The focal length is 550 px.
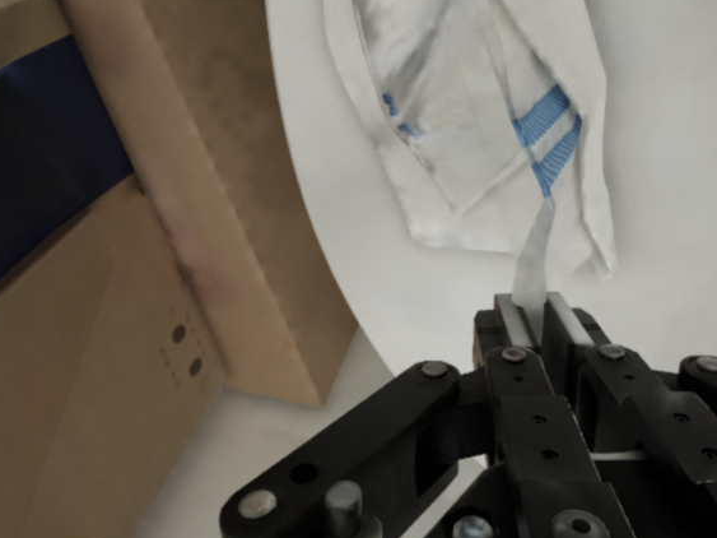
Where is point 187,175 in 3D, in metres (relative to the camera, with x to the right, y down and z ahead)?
(-0.190, -0.105, 0.629)

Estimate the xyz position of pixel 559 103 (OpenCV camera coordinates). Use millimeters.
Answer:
(63, -51, 168)

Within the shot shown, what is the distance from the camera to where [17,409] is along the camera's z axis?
525mm

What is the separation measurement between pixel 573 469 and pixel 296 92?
252mm

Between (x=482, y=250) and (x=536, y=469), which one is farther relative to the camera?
(x=482, y=250)

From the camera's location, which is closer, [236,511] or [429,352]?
[236,511]

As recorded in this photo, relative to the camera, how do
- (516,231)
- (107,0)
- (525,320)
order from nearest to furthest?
(525,320) → (516,231) → (107,0)

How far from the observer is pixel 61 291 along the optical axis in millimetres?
562

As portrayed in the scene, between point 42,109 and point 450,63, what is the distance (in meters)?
0.439

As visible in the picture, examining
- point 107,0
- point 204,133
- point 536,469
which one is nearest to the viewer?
point 536,469

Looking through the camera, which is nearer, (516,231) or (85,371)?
(516,231)

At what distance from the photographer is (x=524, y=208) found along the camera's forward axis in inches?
11.04

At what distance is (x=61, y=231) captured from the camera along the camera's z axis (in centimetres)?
55.7

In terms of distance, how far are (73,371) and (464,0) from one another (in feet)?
1.753

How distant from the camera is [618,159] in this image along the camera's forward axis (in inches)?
10.18

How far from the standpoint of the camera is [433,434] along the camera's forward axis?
115 millimetres

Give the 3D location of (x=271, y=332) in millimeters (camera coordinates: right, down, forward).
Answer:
(-119, 87, 769)

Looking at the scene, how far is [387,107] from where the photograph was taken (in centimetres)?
27.2

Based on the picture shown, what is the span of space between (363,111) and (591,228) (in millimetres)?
125

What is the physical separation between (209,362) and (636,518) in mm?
786

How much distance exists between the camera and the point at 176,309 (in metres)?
0.734

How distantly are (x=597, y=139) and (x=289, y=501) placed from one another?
0.192 meters

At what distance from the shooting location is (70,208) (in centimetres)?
56.5
